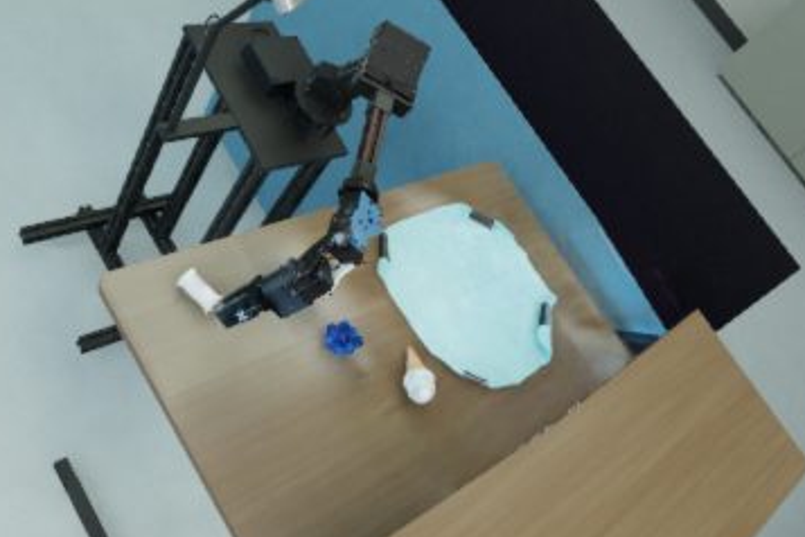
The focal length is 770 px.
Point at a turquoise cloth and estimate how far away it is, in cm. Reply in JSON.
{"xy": [490, 301], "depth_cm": 123.4}
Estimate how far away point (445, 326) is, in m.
1.16
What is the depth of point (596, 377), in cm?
127.5
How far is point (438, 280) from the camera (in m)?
1.20
